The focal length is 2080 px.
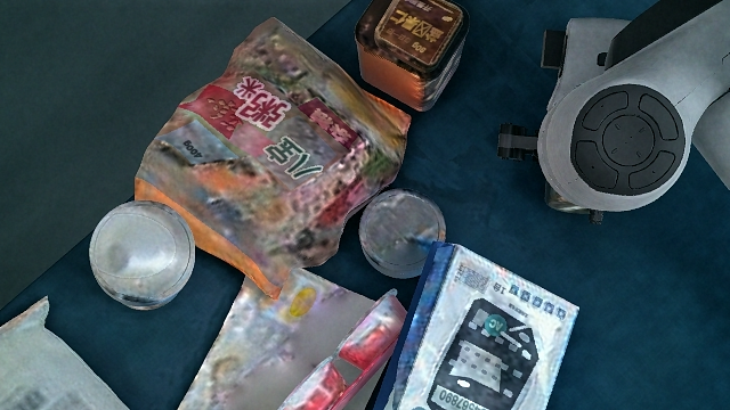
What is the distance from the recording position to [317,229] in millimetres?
1579

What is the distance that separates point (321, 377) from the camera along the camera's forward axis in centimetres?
151.7

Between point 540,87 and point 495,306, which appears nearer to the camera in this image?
point 495,306

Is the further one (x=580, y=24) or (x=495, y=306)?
(x=495, y=306)

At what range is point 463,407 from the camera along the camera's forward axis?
1511 millimetres

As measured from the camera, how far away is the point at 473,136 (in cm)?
163.2

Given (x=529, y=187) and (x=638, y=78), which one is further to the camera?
(x=529, y=187)

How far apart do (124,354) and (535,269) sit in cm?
32.2

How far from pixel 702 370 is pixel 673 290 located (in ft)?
0.214

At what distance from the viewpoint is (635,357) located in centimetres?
158.8

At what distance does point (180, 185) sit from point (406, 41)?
207 mm

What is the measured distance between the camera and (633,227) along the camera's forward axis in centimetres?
161.3

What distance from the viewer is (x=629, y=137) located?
1.268 m

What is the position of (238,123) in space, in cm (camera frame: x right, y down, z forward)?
(-9.5, -6.2, 157.5)

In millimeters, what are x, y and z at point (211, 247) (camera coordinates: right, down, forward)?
(-117, 33, 1582)

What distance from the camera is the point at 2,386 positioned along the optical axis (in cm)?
156.3

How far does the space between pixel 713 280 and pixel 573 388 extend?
0.139 metres
